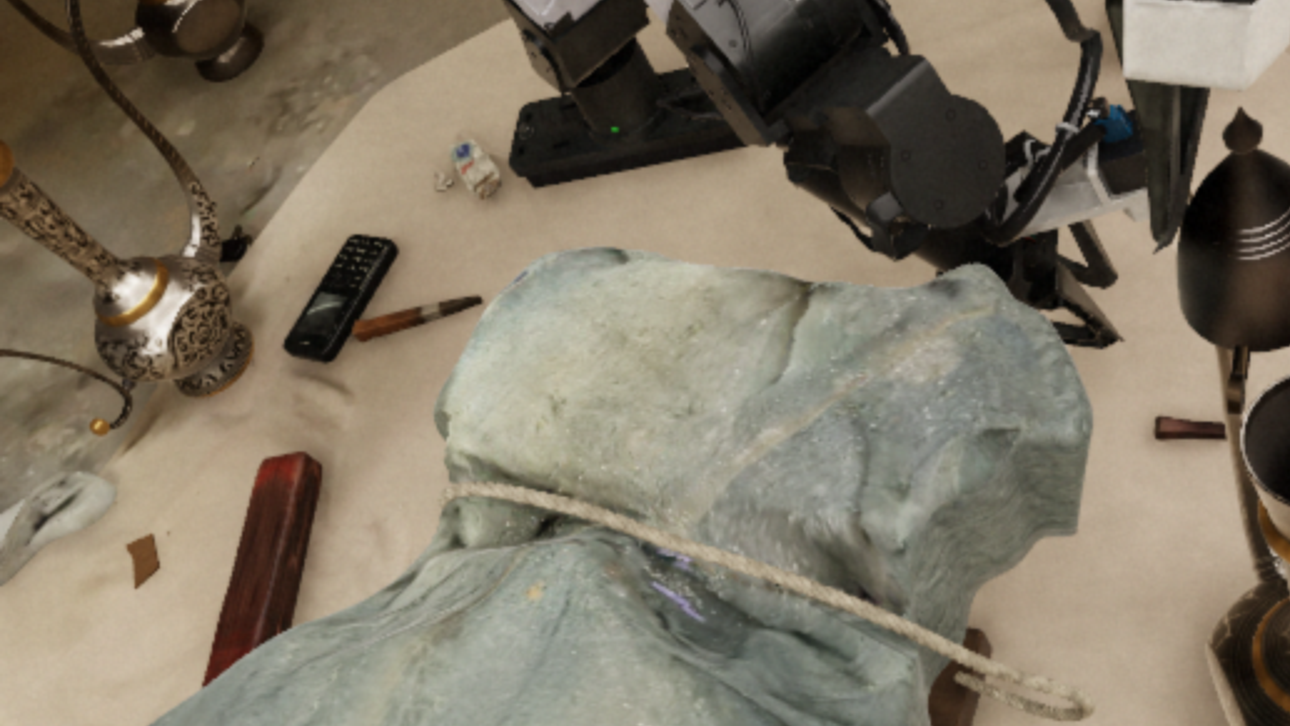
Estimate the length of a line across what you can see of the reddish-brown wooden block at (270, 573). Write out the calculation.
Actual span ≈ 4.5 cm
Opposite edges: (234, 565), (301, 581)
Span in the image = √((301 - 234)² + (581 - 565)²) = 69 px
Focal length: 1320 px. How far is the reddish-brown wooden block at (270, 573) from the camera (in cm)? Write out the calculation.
Depth = focal length · actual span / span in the image = 1320 · 4.5 / 69 = 86.1 cm
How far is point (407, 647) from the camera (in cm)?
47.5
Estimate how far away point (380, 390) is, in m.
0.98
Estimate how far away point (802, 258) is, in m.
0.91
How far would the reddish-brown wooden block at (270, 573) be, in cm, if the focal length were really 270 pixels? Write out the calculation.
Depth = focal length · actual span / span in the image = 270 · 4.5 / 69 = 17.6 cm
